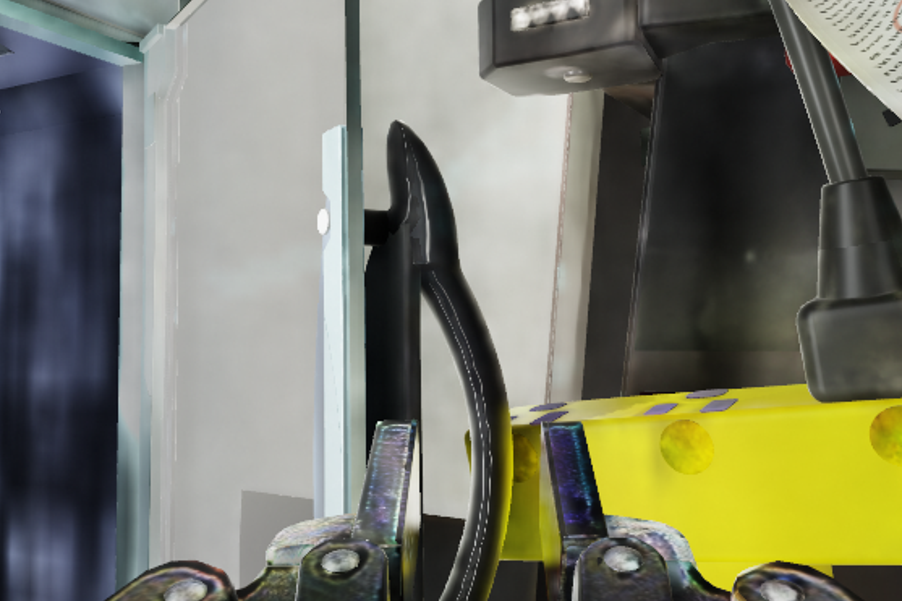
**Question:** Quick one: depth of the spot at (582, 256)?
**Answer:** 11.5 in

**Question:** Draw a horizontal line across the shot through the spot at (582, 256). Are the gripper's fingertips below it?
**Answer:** yes

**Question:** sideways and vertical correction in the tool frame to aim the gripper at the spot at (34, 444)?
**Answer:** left: 6.2 in / down: 3.2 in

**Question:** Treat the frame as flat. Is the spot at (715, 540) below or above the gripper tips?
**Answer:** below

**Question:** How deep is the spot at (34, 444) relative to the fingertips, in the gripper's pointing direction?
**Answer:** 6.1 in

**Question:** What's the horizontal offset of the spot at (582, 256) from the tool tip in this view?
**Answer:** right: 1.3 in

